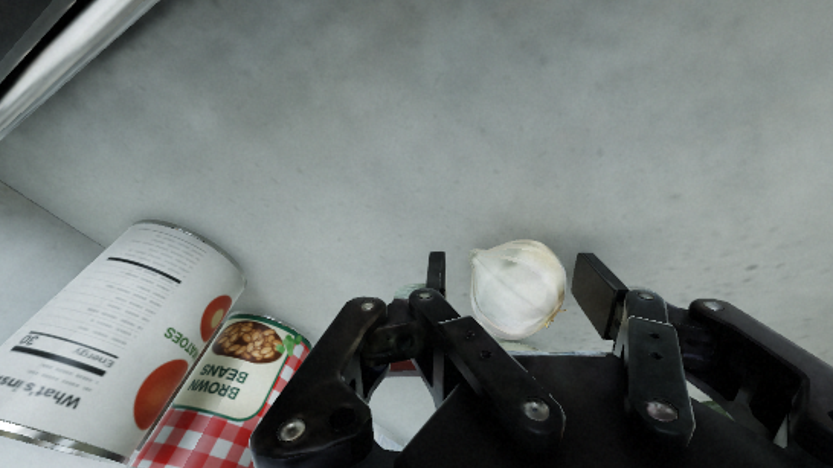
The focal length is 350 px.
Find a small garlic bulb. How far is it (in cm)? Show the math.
Position in the image: (533, 299)
Edges: (516, 240), (519, 339)
Span in pixels = √((519 − 516)² + (339 − 240)²) = 99 px
Real span ≈ 4.4 cm
Depth = focal length × real span / span in pixels = 350 × 4.4 / 99 = 15.6 cm
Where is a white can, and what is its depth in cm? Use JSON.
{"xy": [113, 331], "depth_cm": 16.8}
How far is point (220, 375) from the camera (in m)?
0.243
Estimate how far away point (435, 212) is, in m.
0.165
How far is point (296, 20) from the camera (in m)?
0.113
